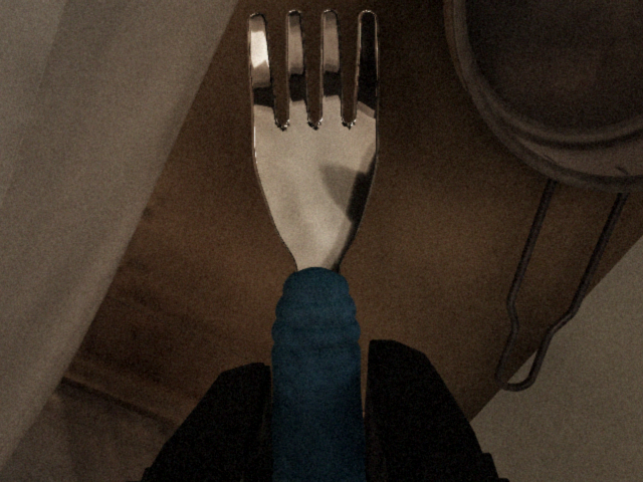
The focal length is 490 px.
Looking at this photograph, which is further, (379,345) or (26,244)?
(379,345)

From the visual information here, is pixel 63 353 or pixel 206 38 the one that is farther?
pixel 63 353

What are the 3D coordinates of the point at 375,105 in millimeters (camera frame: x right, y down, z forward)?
(11, -27, 98)

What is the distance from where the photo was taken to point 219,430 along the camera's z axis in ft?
0.294

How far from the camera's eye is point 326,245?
10.4cm

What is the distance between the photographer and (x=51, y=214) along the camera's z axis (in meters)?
0.067

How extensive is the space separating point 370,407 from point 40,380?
0.088 m

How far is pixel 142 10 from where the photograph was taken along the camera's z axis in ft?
0.202

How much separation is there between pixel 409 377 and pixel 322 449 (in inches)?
0.97

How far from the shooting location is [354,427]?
0.345ft

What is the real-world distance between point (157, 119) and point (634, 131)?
135 millimetres

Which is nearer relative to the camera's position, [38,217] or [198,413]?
[38,217]

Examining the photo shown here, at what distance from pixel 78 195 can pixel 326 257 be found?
0.049 meters

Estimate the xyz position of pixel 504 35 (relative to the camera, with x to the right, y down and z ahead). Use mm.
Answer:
(51, -57, 136)

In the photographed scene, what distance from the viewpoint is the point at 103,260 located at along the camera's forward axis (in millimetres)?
131

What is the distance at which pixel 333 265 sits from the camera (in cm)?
10.4

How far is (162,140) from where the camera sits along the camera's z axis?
125 mm
